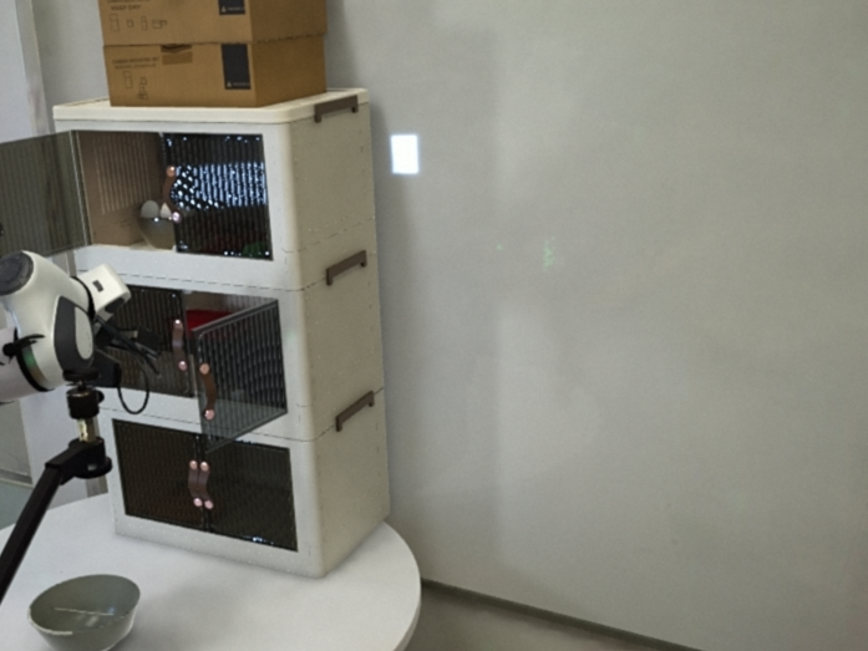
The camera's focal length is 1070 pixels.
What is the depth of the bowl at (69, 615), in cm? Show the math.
Actual size ≈ 16.8 cm
Edges: (41, 637), (138, 588)
Size in pixels = √((138 − 41)² + (637 − 588)²) = 109 px
Distance = focal length × actual size ÷ size in pixels = 1070 × 16.8 ÷ 109 = 164.9 cm
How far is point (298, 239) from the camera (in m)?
1.717
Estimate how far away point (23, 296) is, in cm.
138.2
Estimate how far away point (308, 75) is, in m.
1.826
